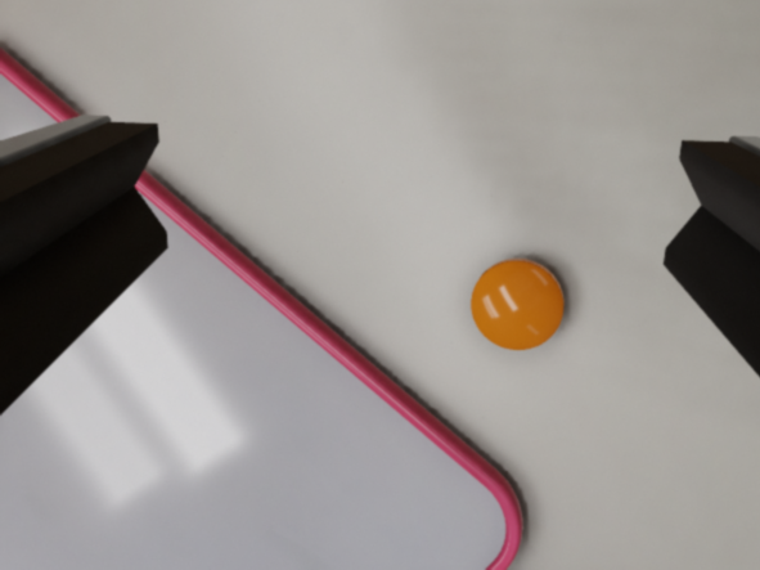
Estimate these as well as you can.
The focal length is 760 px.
lateral and vertical TCP move to the small orange magnet:
Right by 3.2 centimeters, down by 6.8 centimeters.
pixel (755, 413) left-right offset from the jaws:
Right by 10.8 centimeters.
move to pixel (751, 438) in tool frame:
Right by 10.7 centimeters, down by 10.6 centimeters, forward by 8.6 centimeters.
fingertip distance (pixel (361, 128)):
12.7 centimeters.
